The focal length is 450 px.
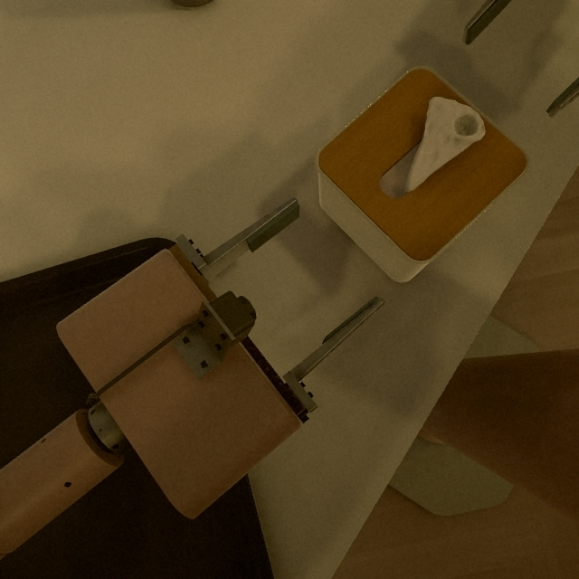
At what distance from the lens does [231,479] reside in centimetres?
26.0

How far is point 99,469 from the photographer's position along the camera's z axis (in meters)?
0.27

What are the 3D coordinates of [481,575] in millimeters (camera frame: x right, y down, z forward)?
(447, 666, 1051)

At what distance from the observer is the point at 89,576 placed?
369mm

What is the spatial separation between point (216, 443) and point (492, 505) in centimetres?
102.7

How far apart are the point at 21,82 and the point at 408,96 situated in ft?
1.28

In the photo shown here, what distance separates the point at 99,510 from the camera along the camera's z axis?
0.38 meters

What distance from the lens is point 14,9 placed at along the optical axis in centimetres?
47.8

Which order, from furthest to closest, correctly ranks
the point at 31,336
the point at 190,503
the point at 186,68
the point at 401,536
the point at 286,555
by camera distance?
the point at 401,536, the point at 186,68, the point at 31,336, the point at 286,555, the point at 190,503

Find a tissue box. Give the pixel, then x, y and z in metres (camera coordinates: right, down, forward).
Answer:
[435, 158], at (0.101, -0.091, 0.313)

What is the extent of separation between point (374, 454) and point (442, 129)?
0.26 meters

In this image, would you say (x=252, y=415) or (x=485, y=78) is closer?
(x=252, y=415)

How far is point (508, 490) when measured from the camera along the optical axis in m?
1.05

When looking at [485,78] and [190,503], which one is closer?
[190,503]

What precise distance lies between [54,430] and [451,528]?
1.07 m

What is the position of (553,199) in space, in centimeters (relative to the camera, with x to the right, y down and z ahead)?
(23.2, -7.9, 39.7)

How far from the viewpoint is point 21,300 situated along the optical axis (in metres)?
0.41

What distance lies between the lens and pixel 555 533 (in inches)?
41.51
